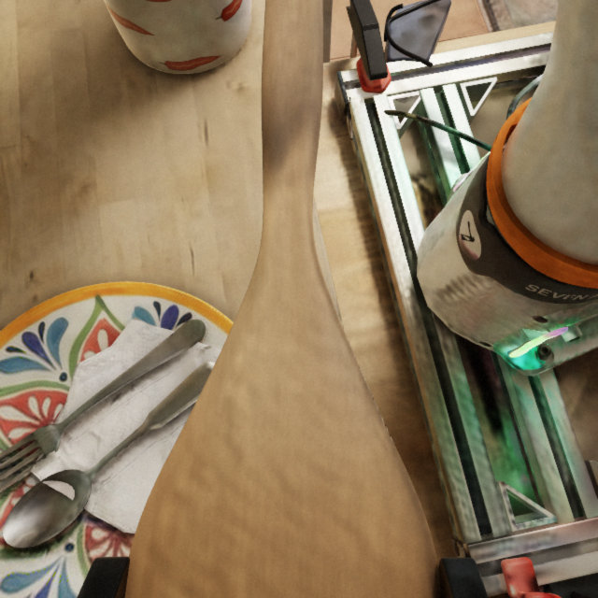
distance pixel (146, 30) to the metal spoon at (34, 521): 0.41 m
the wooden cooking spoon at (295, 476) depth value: 0.11 m
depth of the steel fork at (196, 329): 0.40 m
